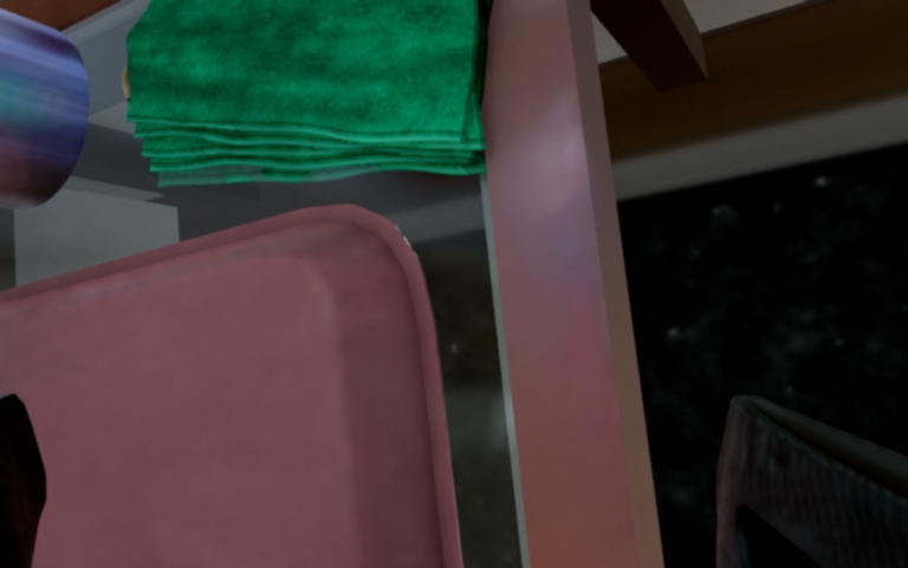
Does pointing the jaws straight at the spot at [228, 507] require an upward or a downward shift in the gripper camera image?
Down.
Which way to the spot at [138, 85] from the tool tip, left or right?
Left.
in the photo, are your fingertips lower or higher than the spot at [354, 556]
Higher.
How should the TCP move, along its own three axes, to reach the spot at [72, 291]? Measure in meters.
Left by 0.204 meters / down by 0.123 meters / forward by 0.300 meters.
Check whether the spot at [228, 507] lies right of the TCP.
No.
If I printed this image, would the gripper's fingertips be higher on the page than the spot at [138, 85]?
No.
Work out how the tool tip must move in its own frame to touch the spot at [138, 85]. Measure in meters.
Left by 0.169 meters / down by 0.020 meters / forward by 0.353 meters.
